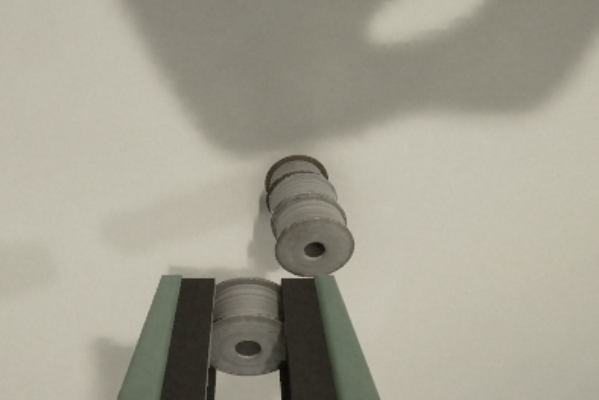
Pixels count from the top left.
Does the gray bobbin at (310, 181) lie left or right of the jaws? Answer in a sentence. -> The gray bobbin at (310, 181) lies to the gripper's right.
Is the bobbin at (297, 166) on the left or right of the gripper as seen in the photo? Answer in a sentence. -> To grasp the bobbin at (297, 166), the jaws have to slide right.
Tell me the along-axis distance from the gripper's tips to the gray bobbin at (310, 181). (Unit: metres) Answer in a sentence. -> Along where the gripper points, the separation between its tips and the gray bobbin at (310, 181) is 0.040 metres.
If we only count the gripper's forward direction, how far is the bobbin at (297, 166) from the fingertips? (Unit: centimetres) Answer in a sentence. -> The fingertips would draw even with the bobbin at (297, 166) after a forward move of 5.0 centimetres.
